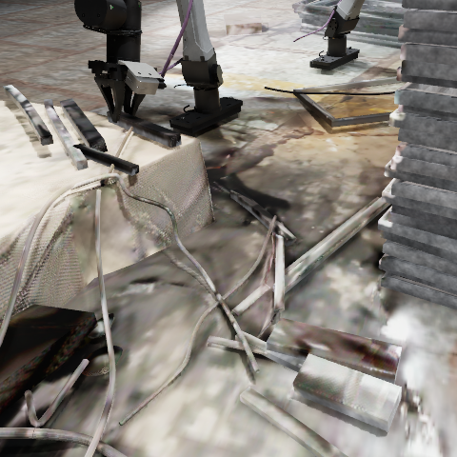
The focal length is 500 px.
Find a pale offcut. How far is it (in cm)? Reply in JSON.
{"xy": [351, 401], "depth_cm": 53.1}
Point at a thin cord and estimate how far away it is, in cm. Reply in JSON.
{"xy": [129, 417], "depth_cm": 55.2}
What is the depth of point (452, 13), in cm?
51.6
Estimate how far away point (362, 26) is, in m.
1.975
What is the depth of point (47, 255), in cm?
68.1
